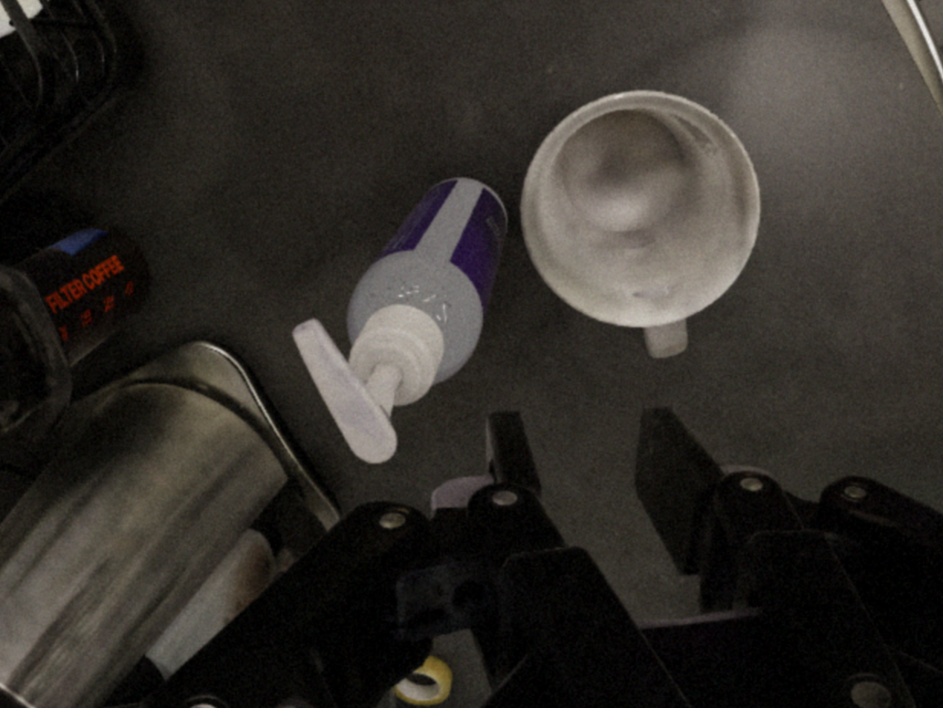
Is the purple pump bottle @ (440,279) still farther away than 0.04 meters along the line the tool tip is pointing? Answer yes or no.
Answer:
Yes.
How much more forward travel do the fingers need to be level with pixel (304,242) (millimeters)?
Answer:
About 252 millimeters along the axis.
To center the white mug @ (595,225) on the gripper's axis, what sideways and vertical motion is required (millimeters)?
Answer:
Move the gripper 51 millimeters right and 17 millimeters up.
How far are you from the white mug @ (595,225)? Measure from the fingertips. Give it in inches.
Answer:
Roughly 8.6 inches.
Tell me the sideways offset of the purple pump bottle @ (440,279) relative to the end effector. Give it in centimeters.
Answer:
It comes to 2.9 centimeters left.
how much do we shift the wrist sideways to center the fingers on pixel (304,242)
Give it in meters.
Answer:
Around 0.098 meters left.
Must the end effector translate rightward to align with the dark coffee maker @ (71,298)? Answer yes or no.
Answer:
No.
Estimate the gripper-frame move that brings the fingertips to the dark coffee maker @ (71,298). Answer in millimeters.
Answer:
In the end effector's own frame, reaching the dark coffee maker @ (71,298) takes a move of 214 millimeters left, 14 millimeters down and 195 millimeters forward.
